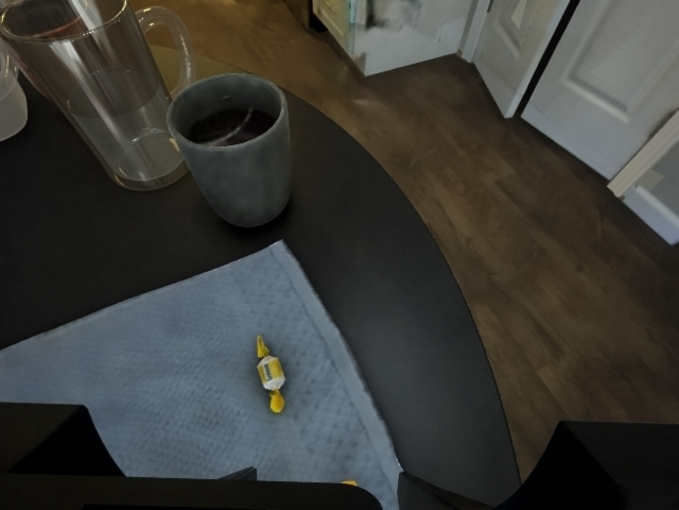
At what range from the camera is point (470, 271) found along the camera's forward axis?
118.1cm

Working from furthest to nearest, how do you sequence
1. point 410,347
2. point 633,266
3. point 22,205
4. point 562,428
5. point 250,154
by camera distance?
point 633,266 → point 22,205 → point 410,347 → point 250,154 → point 562,428

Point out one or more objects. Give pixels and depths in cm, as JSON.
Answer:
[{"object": "gray mug", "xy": [234, 176], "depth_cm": 26.5}, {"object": "sweet", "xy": [272, 370], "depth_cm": 25.4}]

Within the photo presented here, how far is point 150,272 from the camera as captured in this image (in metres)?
0.314

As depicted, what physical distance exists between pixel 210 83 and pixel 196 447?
0.273 metres

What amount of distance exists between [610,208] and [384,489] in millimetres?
1518

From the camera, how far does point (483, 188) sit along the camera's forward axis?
1374 millimetres

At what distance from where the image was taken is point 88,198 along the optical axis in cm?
35.9

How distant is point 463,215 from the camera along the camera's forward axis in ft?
4.281

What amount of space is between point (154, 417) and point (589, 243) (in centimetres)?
142.8

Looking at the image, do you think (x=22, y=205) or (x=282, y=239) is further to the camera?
(x=22, y=205)

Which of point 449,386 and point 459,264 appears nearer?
point 449,386

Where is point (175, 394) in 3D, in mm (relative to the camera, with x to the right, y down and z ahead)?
(-116, 99, 251)

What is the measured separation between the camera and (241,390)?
25.3 cm

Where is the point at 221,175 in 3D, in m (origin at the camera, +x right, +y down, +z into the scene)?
(-0.088, -0.059, 0.264)

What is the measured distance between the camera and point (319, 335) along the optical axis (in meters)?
0.281

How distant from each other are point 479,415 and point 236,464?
0.561 ft

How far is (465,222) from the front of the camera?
1287 millimetres
